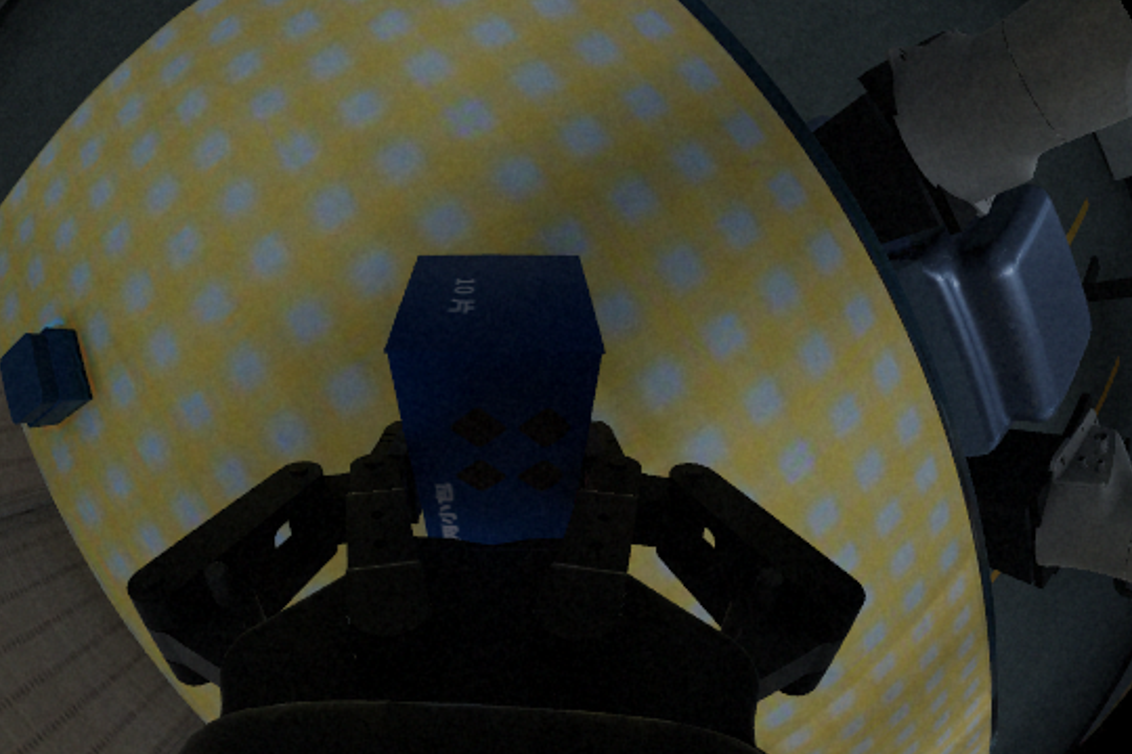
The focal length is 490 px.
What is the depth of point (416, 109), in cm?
30.7
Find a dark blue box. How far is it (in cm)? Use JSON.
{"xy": [45, 382], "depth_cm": 24.9}
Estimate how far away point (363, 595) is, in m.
0.062
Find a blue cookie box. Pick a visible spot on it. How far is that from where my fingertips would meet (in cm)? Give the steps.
Where the fingertips would meet: pixel (498, 440), depth: about 15.6 cm
Blue cookie box: pixel (495, 480), depth: about 12.5 cm
Forward = object depth - fingertip depth = 12.5 - 15.6 = -3.1 cm
Right of the fingertips: about 0.0 cm
Down from the fingertips: about 0.5 cm
Distance = sqrt(forward^2 + right^2 + down^2) = sqrt((-3.1)^2 + 0.0^2 + 0.5^2) = 3.1 cm
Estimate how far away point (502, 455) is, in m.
0.118
